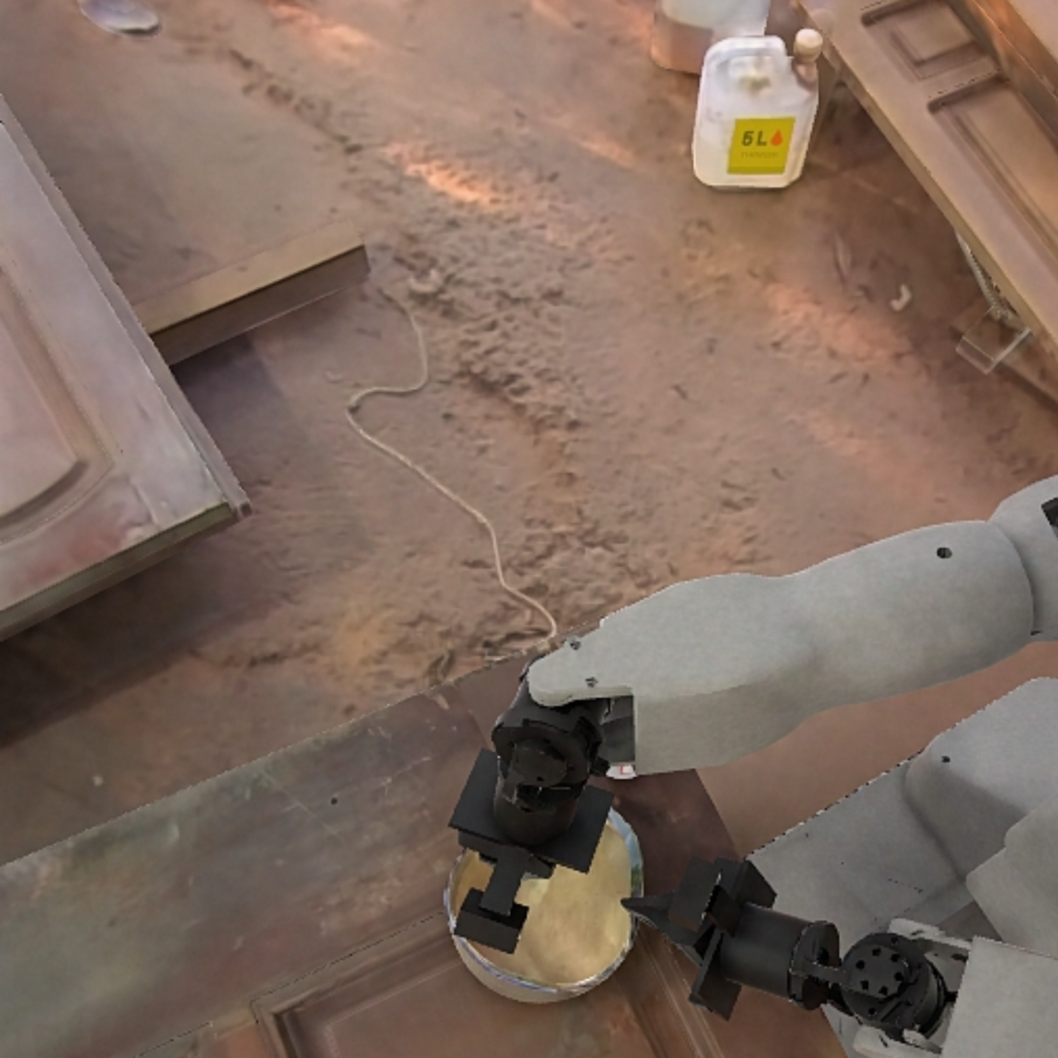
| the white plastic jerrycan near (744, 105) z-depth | 2.09 meters |
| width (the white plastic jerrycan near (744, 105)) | 0.19 meters |
